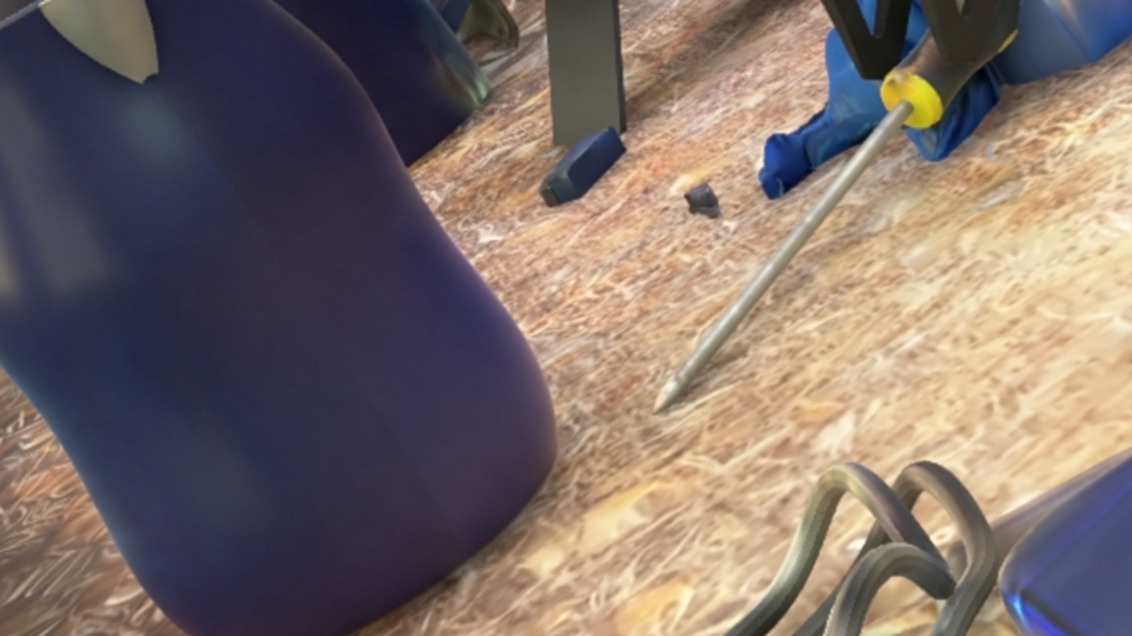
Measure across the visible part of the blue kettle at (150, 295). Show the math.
Actual size: about 13.5 cm
Endpoints: (15, 383), (391, 139)
Apparent size = sqrt((391 - 15)^2 + (383 - 139)^2) = 448 px
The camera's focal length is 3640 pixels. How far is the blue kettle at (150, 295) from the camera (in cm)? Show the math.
Depth = focal length * actual size / apparent size = 3640 * 13.5 / 448 = 109.7 cm
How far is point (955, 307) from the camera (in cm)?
110.2
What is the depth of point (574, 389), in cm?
122.3
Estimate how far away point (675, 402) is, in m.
1.157
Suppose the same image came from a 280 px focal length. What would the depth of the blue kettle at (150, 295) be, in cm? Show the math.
Depth = focal length * actual size / apparent size = 280 * 13.5 / 448 = 8.4 cm
